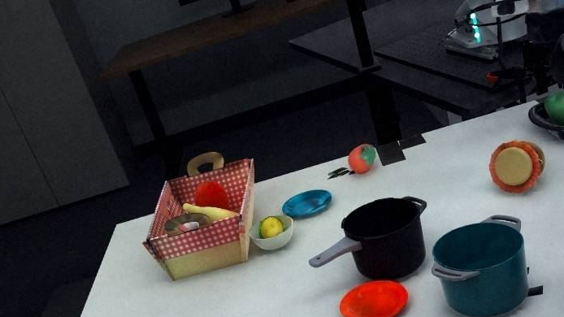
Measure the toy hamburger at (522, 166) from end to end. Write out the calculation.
Physical size ≈ 8.4 cm
Endpoints: (489, 164), (543, 168)
Apparent size = √((543 − 489)² + (168 − 164)²) = 54 px
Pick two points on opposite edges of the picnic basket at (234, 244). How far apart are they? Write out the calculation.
Physical size ≈ 18.3 cm
Endpoints: (155, 211), (251, 223)
Apparent size = √((251 − 155)² + (223 − 211)²) = 97 px
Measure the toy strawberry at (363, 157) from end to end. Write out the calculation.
Physical size ≈ 5.7 cm
Endpoints: (349, 165), (375, 152)
Apparent size = √((375 − 349)² + (165 − 152)²) = 29 px
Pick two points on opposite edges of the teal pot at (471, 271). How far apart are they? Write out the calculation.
Physical size ≈ 11.9 cm
Endpoints: (431, 273), (526, 262)
Apparent size = √((526 − 431)² + (273 − 262)²) = 96 px
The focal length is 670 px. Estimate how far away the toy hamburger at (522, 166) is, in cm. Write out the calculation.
Distance from the camera = focal length × physical size ÷ apparent size = 670 × 8.4 ÷ 54 = 104.2 cm
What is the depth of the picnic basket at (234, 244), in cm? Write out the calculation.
Distance from the camera = focal length × physical size ÷ apparent size = 670 × 18.3 ÷ 97 = 126.4 cm
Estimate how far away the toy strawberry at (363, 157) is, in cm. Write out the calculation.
Distance from the camera = focal length × physical size ÷ apparent size = 670 × 5.7 ÷ 29 = 131.7 cm
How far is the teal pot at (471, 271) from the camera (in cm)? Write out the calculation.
Distance from the camera = focal length × physical size ÷ apparent size = 670 × 11.9 ÷ 96 = 83.1 cm
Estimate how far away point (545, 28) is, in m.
1.143
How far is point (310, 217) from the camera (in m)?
1.260
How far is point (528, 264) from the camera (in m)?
0.930
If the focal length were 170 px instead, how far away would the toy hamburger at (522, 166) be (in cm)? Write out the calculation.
Distance from the camera = focal length × physical size ÷ apparent size = 170 × 8.4 ÷ 54 = 26.4 cm
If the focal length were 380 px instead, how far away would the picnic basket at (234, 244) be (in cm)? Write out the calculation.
Distance from the camera = focal length × physical size ÷ apparent size = 380 × 18.3 ÷ 97 = 71.7 cm
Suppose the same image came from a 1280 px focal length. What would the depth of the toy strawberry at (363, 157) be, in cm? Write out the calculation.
Distance from the camera = focal length × physical size ÷ apparent size = 1280 × 5.7 ÷ 29 = 251.6 cm
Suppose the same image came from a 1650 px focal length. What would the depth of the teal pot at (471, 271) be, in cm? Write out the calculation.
Distance from the camera = focal length × physical size ÷ apparent size = 1650 × 11.9 ÷ 96 = 204.5 cm
